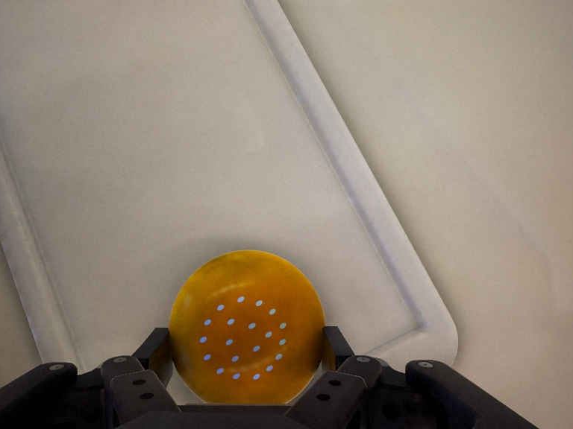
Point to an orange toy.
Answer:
(240, 337)

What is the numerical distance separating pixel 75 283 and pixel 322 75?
0.600 feet

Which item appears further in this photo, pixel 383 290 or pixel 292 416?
pixel 383 290

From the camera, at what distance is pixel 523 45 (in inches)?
9.23

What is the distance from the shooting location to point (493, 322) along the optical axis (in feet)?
0.67

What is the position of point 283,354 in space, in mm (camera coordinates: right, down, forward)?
(-2, 58, 157)

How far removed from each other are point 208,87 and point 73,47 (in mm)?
87

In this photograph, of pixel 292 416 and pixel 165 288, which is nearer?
pixel 292 416

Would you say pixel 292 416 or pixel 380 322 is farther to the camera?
pixel 380 322

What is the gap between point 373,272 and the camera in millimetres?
201

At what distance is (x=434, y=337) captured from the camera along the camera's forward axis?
0.628 feet

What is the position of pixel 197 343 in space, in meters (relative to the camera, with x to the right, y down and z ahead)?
(-0.037, 0.054, 0.154)

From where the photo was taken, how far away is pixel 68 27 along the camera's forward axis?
219mm

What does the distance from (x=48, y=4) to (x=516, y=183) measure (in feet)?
0.97

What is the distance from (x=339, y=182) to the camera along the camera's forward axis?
0.21 metres

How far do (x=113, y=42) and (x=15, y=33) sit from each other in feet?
0.20

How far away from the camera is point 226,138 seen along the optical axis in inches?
8.31

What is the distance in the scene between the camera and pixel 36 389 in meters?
0.10
